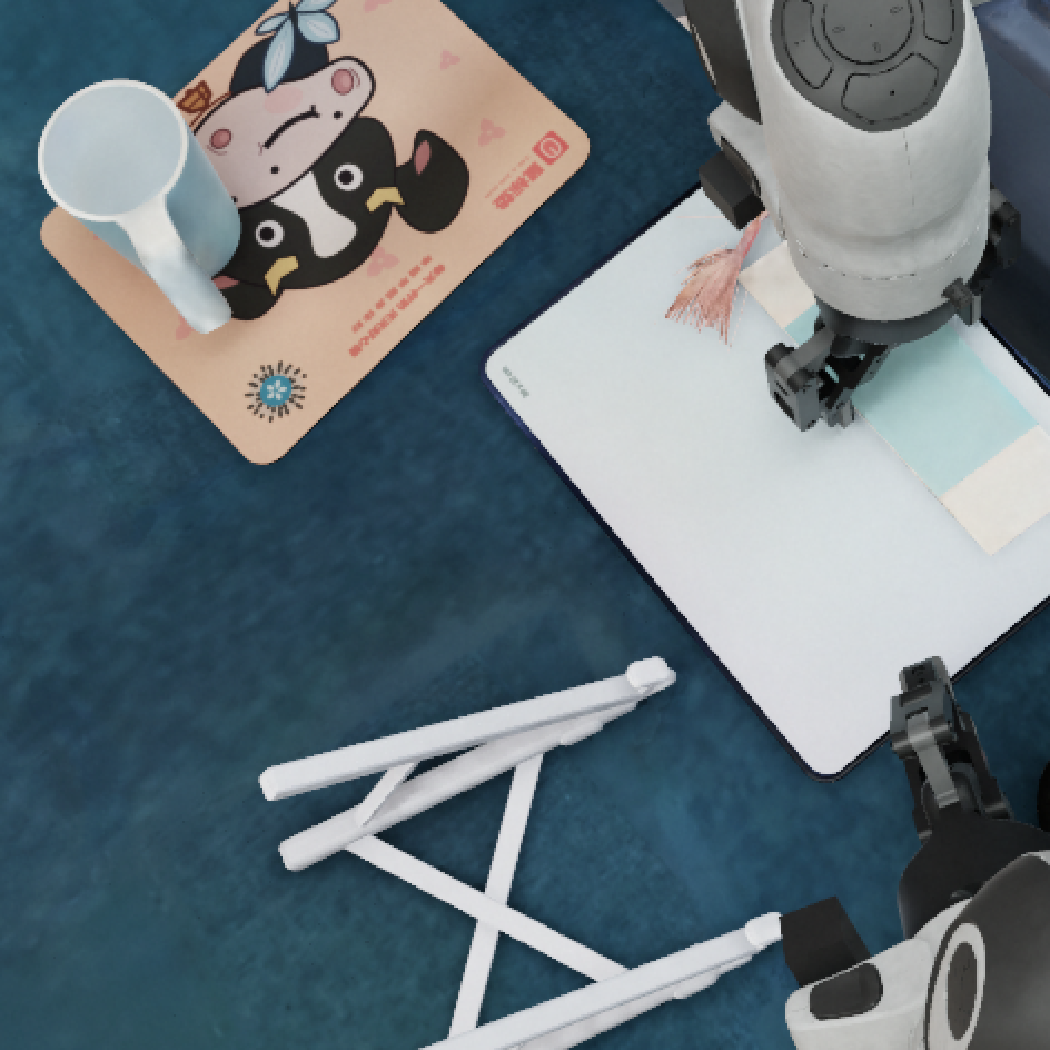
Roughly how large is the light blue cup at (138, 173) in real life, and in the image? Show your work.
Actual span ≈ 11.7 cm
Edges: (62, 104), (231, 259)
Apparent span = √((231 - 62)² + (259 - 104)²) = 229 px
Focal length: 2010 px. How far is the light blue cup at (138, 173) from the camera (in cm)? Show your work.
Depth = focal length · actual span / apparent span = 2010 · 11.7 / 229 = 102.7 cm
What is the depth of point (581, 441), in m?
1.05
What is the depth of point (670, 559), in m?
1.04
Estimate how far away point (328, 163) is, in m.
1.11
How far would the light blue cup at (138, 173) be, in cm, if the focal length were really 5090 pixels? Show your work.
Depth = focal length · actual span / apparent span = 5090 · 11.7 / 229 = 260.1 cm
